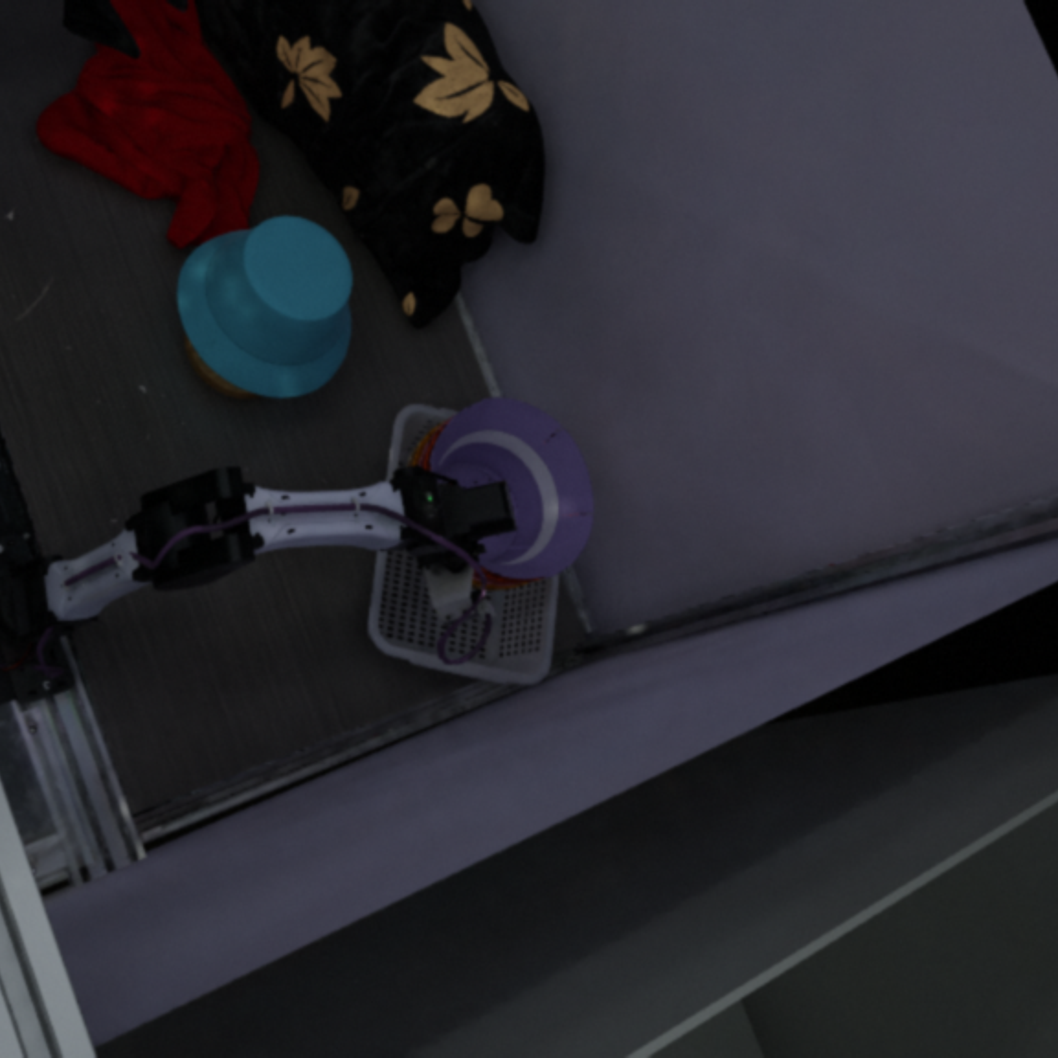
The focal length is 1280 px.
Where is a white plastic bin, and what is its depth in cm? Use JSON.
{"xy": [507, 665], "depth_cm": 173.7}
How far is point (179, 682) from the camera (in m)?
1.591
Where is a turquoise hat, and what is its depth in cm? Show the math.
Position in the image: (292, 331)
Edges: (264, 222), (264, 394)
Apparent size = 394 - 222 = 172 px
True size ≈ 21.0 cm
Distance from the camera = focal length * true size / apparent size = 1280 * 21.0 / 172 = 156.3 cm
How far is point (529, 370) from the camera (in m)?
1.857
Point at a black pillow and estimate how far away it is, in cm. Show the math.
Position in the image: (373, 103)
Edges: (308, 165), (488, 33)
Apparent size = sqrt((488 - 308)^2 + (165 - 33)^2) = 223 px
True size ≈ 30.4 cm
Distance from the camera = focal length * true size / apparent size = 1280 * 30.4 / 223 = 174.5 cm
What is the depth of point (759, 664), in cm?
110.9
